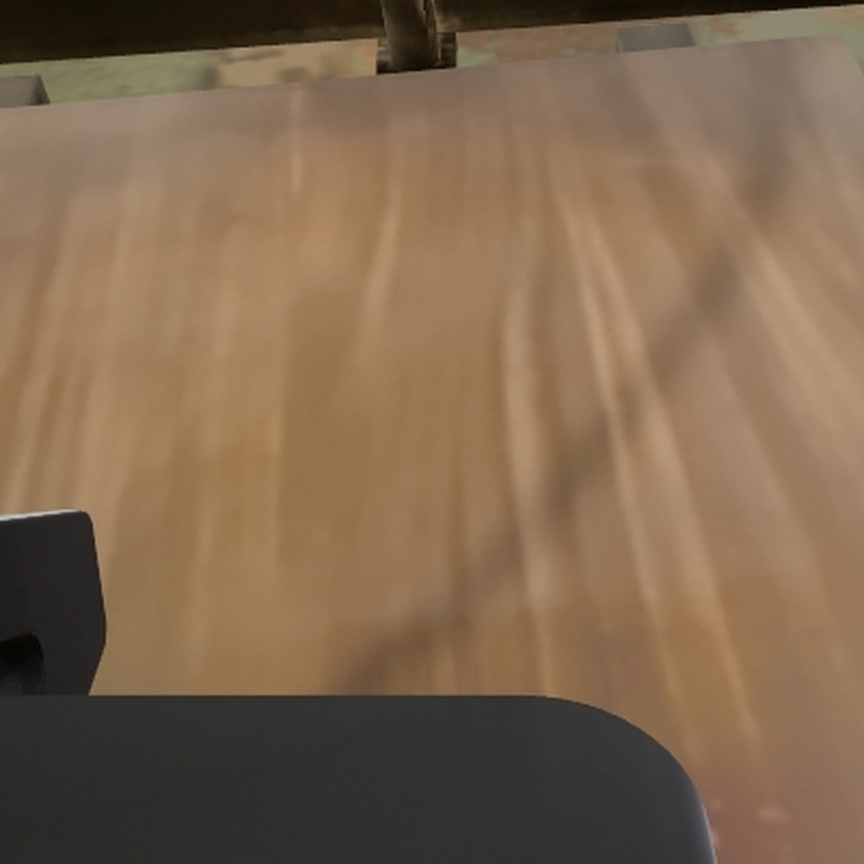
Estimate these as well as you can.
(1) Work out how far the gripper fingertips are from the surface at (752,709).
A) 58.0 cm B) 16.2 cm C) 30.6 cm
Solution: B
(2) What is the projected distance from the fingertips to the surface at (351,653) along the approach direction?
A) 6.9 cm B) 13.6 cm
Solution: B
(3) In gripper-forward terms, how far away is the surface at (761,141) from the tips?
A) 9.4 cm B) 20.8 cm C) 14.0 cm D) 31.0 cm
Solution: D
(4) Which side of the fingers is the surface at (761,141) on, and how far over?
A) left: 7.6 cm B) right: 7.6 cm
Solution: B
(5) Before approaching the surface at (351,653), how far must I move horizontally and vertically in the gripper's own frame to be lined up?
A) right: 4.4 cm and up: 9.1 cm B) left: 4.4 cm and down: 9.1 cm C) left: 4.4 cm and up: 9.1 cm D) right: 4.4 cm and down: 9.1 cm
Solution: B
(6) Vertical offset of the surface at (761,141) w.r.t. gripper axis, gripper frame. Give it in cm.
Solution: up: 0.5 cm
